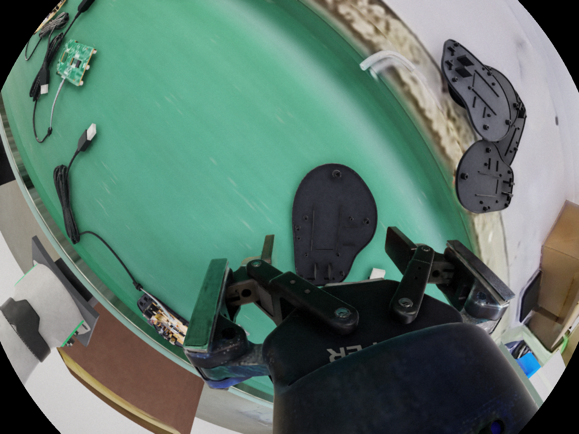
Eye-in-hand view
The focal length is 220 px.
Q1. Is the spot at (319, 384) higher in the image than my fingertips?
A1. No

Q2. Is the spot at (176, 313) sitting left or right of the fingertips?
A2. Left

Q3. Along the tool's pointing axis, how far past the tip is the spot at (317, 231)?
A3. 0.8 centimetres

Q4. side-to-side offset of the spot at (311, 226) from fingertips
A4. 1.5 centimetres to the left

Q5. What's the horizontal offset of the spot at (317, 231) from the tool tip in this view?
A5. 0.9 centimetres to the left

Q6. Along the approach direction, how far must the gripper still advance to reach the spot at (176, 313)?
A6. 1.1 centimetres

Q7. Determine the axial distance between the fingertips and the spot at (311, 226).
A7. 0.8 centimetres

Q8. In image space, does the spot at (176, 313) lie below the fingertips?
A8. Yes

